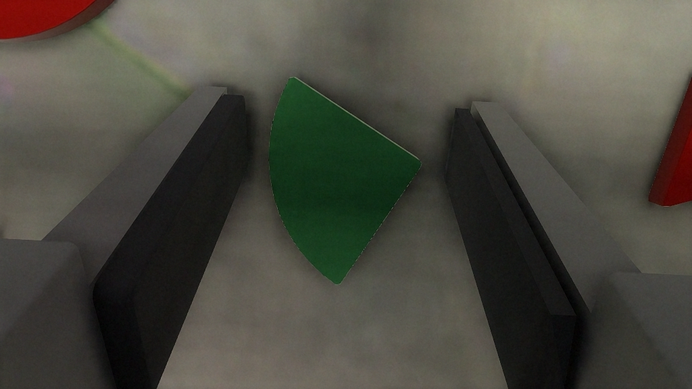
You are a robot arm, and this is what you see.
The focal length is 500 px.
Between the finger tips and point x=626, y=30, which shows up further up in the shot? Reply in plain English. In the shot, point x=626, y=30 appears further up.
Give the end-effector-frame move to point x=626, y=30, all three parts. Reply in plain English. Go 0.044 m right, 0.015 m up and 0.010 m forward.
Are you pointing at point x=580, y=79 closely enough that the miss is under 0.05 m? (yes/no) Yes
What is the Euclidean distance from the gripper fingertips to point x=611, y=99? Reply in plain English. Around 0.044 m, I'd say.
